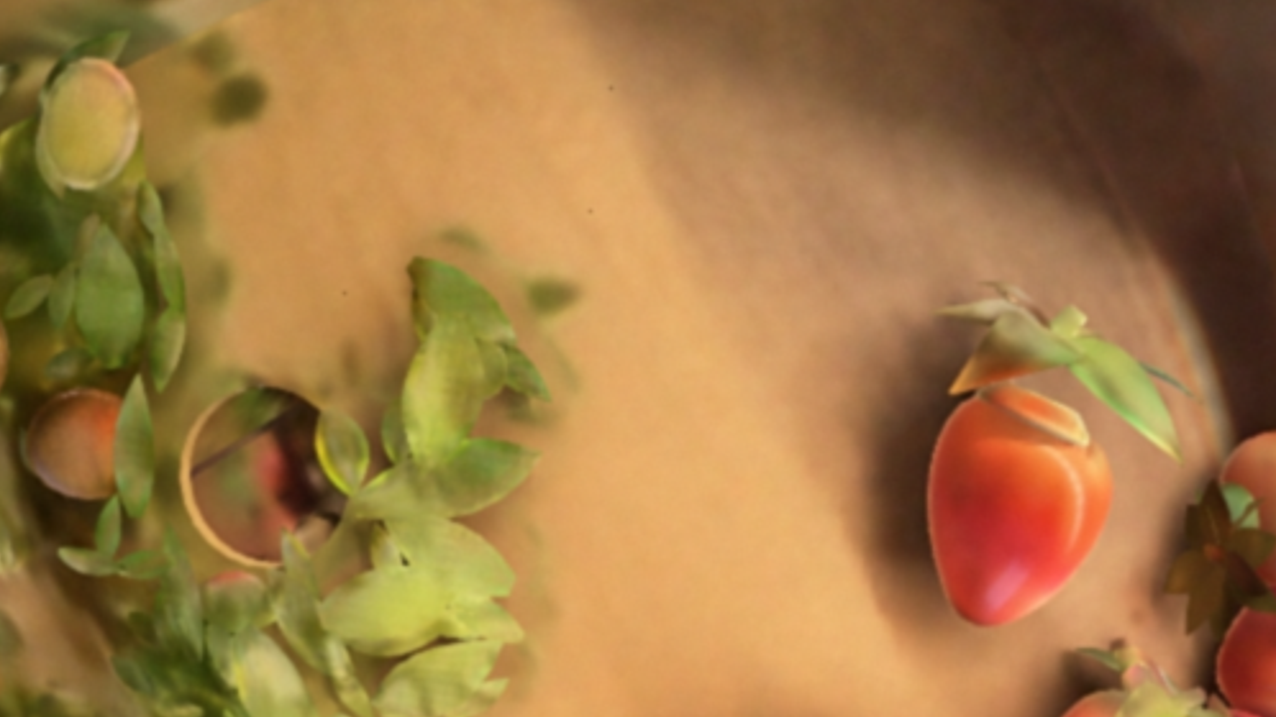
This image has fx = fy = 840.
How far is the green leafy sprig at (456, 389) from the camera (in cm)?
9.4
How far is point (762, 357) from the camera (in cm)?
9.9
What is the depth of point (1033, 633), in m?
0.100
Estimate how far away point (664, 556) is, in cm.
10.0
